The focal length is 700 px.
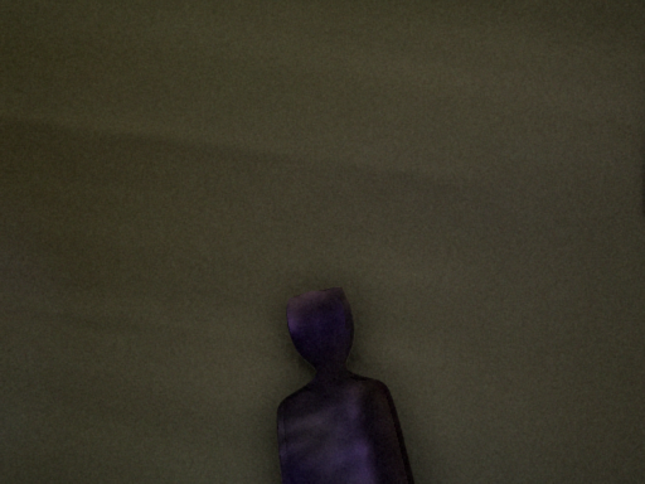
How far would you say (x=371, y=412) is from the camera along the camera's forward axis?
0.12m

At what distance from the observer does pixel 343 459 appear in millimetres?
121

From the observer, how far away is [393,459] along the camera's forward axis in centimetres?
12.1

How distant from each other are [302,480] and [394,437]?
0.058 feet

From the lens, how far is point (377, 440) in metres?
0.12

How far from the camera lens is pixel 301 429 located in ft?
0.41

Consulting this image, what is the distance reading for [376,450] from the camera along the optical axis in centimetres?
12.1

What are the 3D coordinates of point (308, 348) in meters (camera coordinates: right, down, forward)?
(-0.003, 0.020, 0.133)

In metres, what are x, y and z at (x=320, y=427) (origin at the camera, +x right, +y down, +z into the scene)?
(0.000, 0.033, 0.123)

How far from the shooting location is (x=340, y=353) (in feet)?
0.43

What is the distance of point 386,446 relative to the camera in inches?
4.80
